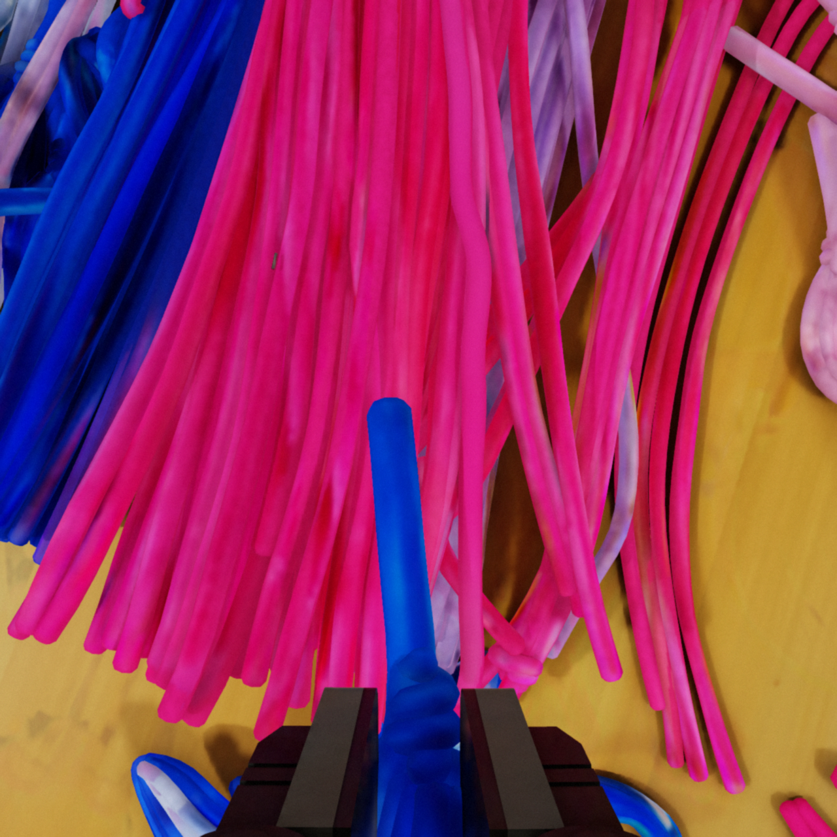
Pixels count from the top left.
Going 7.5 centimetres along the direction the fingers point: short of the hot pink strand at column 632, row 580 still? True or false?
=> true
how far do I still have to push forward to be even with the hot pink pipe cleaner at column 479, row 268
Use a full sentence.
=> The forward distance from the fingertips along the tool axis to the hot pink pipe cleaner at column 479, row 268 is 10.2 centimetres.
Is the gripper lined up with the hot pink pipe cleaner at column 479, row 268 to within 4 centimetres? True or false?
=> false
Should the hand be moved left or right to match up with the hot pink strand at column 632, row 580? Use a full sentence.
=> With the gripper as reference, the hot pink strand at column 632, row 580 sits to the right.
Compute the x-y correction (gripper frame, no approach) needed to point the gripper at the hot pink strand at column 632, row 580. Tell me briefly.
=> Go 6.9 centimetres to the right and 1.5 centimetres down.
